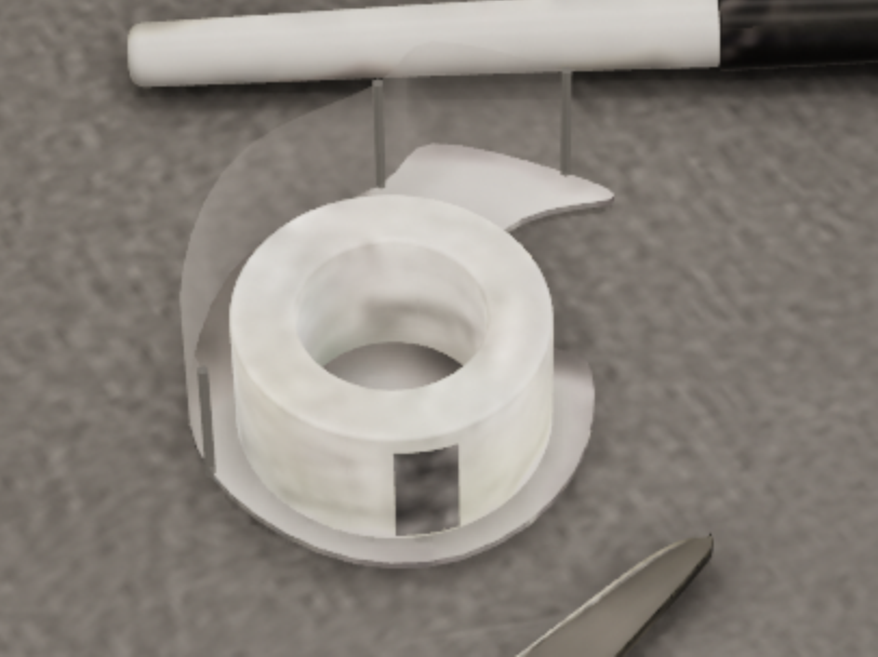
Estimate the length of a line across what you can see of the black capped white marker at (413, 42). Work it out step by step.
Physical size ≈ 8.5 cm
Edge pixels: (127, 58), (719, 26)
Size in the image = √((719 − 127)² + (58 − 26)²) = 593 px
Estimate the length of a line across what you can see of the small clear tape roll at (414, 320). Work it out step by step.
Physical size ≈ 5.3 cm
Edge pixels: (182, 283), (553, 318)
Size in the image = √((553 − 182)² + (318 − 283)²) = 373 px
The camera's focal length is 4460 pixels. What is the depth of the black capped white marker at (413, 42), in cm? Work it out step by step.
Distance from the camera = focal length × physical size / size in the image = 4460 × 8.5 / 593 = 63.9 cm
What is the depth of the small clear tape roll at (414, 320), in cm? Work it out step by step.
Distance from the camera = focal length × physical size / size in the image = 4460 × 5.3 / 373 = 63.4 cm
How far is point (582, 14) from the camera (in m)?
0.639
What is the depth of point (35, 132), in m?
0.643
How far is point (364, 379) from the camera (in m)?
0.608
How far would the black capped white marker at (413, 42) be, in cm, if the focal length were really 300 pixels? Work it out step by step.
Distance from the camera = focal length × physical size / size in the image = 300 × 8.5 / 593 = 4.3 cm
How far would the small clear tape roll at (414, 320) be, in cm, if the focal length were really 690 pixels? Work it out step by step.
Distance from the camera = focal length × physical size / size in the image = 690 × 5.3 / 373 = 9.8 cm
